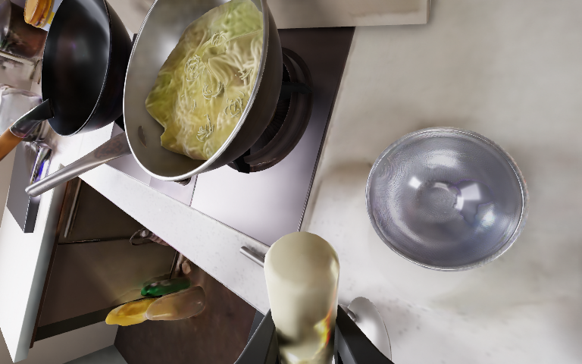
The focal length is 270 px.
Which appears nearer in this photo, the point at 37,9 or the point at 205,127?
the point at 205,127

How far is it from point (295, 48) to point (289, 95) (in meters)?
0.096

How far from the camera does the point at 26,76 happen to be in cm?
129.0

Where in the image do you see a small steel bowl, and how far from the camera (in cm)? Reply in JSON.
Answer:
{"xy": [423, 192], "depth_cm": 34.3}

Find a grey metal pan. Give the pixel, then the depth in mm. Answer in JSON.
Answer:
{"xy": [155, 95], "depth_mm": 469}

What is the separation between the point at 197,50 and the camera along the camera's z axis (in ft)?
1.460

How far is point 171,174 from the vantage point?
14.82 inches

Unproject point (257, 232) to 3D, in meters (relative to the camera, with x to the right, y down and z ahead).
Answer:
(-0.059, 0.089, 0.473)

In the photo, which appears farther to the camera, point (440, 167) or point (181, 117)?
point (181, 117)

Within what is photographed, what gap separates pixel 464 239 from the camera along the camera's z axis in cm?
29.4

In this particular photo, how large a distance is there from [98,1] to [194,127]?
0.450 m

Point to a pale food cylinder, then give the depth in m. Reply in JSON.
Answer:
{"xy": [306, 337], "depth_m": 0.078}

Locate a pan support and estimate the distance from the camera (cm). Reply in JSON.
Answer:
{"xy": [287, 133], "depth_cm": 43.2}

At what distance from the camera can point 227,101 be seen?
0.392 meters

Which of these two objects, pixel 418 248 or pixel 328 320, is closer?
pixel 328 320

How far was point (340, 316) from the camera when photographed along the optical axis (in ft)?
0.288

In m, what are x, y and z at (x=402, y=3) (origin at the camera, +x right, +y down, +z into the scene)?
(0.142, -0.228, 0.344)

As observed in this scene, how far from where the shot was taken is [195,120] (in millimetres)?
420

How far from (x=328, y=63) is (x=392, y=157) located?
0.202 m

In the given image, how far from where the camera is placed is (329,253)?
0.075m

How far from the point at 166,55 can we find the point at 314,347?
522mm
